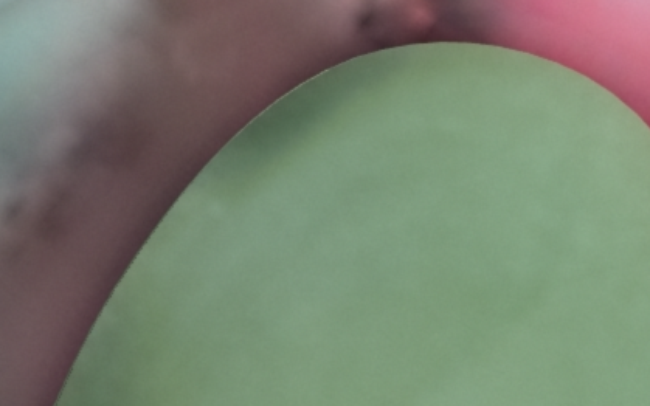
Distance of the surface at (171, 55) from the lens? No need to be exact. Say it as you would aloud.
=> Sixteen centimetres
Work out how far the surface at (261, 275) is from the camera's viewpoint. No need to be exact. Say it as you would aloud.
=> Fourteen centimetres
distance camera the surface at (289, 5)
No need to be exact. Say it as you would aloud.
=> Sixteen centimetres
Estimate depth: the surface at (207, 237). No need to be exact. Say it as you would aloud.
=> Fourteen centimetres
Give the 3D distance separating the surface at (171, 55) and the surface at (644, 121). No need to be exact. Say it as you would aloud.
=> Four centimetres
